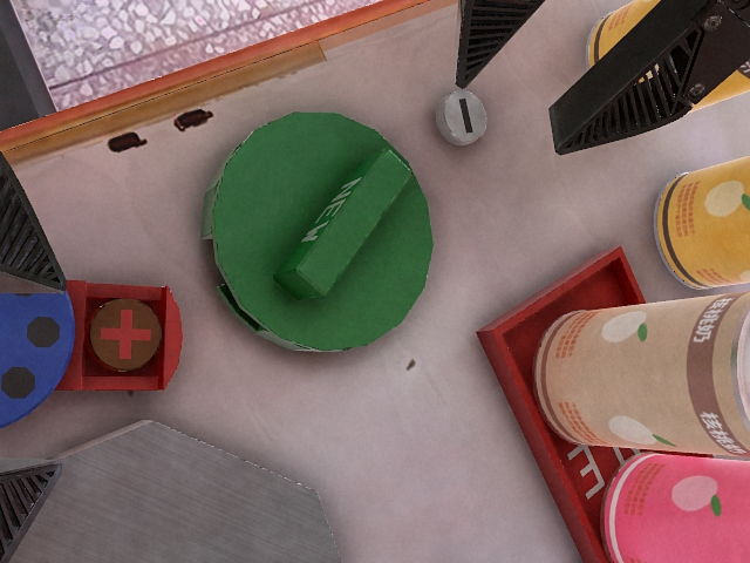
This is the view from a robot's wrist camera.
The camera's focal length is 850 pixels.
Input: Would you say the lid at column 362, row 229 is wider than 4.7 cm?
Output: Yes
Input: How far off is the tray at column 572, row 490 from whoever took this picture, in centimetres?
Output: 37 cm
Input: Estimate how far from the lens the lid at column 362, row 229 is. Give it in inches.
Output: 12 in
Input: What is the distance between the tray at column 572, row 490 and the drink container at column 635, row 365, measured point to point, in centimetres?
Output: 7 cm
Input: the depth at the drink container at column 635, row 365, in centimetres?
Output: 32 cm
